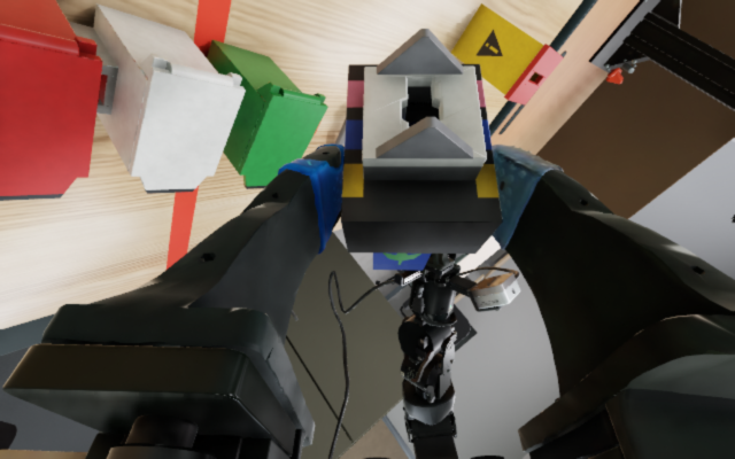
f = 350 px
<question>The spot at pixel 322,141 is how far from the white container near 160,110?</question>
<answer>22.8 centimetres.</answer>
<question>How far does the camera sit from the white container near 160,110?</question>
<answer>16.8 centimetres.</answer>
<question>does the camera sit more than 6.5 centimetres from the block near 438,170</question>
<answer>Yes.</answer>
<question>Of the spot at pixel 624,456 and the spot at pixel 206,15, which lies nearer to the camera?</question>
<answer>The spot at pixel 624,456.</answer>
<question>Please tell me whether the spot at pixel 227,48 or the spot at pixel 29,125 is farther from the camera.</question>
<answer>The spot at pixel 227,48.</answer>
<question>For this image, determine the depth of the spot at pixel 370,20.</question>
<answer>30.4 centimetres.</answer>
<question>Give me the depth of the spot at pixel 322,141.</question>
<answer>38.6 centimetres.</answer>
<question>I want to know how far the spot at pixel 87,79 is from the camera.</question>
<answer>14.0 centimetres.</answer>
